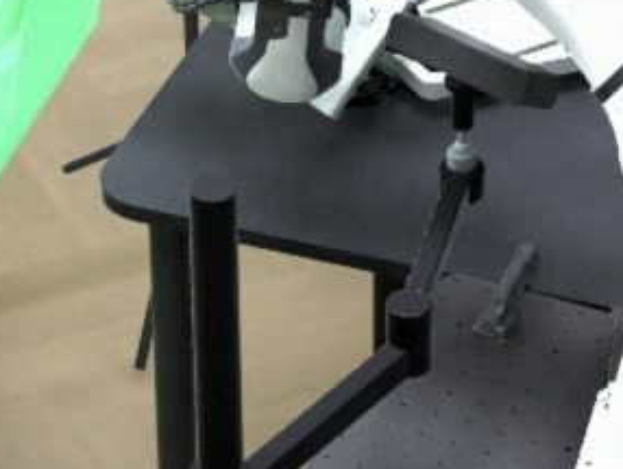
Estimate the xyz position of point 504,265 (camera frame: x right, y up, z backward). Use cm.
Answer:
(17.4, -2.8, -331.5)

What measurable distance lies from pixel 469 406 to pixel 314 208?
34.4 cm

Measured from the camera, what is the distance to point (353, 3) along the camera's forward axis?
336.1 centimetres

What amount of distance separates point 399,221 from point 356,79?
137 mm

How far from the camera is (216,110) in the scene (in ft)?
11.557

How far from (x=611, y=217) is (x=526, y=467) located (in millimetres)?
395

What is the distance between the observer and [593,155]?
345.4 centimetres

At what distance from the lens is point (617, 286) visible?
10.783 ft

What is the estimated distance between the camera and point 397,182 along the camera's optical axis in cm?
342.2

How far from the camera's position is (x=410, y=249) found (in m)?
3.336

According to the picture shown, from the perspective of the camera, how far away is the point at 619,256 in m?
3.324

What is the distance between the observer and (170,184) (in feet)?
11.231

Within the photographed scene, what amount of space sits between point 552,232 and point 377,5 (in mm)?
261

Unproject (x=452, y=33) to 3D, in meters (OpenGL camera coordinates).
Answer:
(0.116, 0.166, -3.040)

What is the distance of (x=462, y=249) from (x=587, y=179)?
0.529ft

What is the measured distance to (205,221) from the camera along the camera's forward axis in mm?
2623

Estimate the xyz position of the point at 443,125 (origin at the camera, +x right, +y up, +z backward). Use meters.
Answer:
(0.125, 0.104, -3.497)
